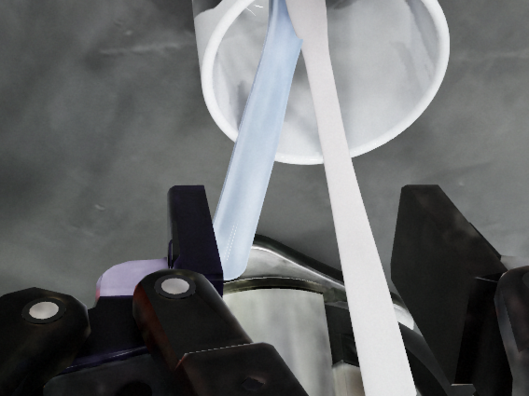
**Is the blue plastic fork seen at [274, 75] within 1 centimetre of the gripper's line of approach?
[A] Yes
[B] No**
[B]

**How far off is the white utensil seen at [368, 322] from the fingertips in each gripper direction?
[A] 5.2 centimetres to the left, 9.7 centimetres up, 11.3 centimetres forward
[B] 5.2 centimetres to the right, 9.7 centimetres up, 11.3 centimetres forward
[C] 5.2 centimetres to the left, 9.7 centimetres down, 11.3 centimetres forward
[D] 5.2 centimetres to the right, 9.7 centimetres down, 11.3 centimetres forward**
[D]

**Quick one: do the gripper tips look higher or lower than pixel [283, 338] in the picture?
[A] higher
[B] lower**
[A]

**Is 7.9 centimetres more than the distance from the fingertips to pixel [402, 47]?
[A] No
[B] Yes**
[A]

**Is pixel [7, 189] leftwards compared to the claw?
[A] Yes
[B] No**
[A]

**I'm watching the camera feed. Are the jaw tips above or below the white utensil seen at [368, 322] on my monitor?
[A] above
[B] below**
[A]

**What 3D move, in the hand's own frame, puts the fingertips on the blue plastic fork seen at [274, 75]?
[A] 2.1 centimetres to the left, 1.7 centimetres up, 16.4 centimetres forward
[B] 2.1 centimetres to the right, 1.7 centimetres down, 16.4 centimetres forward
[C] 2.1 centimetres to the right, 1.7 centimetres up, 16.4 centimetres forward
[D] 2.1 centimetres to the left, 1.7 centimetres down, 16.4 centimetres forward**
[B]

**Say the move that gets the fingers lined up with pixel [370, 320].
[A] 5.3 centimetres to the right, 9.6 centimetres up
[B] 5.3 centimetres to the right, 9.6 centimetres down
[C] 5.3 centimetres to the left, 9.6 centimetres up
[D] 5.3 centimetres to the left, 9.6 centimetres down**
[B]

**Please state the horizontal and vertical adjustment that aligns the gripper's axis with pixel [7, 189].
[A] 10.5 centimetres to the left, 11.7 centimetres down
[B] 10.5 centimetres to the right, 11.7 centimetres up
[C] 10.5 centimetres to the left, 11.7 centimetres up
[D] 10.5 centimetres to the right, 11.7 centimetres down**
[A]

